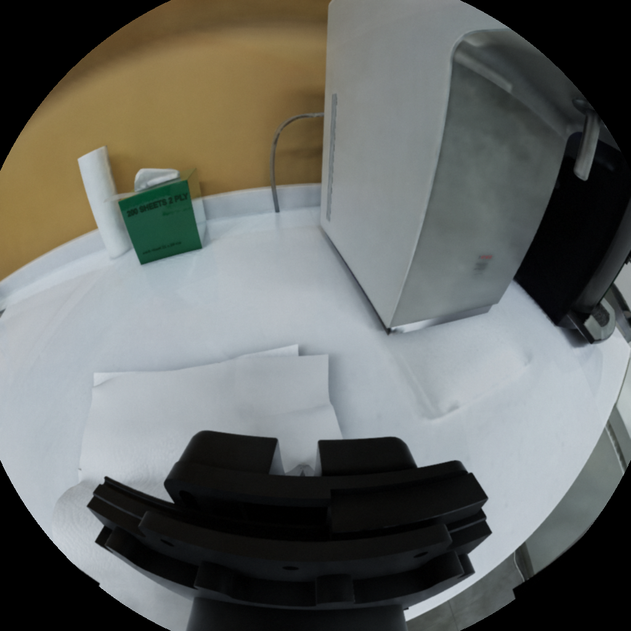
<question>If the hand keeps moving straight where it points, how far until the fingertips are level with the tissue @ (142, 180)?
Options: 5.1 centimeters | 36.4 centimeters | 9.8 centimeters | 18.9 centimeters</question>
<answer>18.9 centimeters</answer>
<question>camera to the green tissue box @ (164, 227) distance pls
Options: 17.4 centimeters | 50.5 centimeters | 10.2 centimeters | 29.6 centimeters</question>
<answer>29.6 centimeters</answer>
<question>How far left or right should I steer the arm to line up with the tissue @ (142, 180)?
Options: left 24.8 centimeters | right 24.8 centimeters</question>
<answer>left 24.8 centimeters</answer>
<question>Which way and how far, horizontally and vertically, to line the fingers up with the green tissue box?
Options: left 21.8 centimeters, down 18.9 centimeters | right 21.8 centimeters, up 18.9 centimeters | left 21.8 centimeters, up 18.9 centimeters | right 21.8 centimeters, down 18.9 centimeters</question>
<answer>left 21.8 centimeters, up 18.9 centimeters</answer>
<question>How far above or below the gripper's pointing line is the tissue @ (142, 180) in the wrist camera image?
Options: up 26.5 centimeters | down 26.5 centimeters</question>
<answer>up 26.5 centimeters</answer>
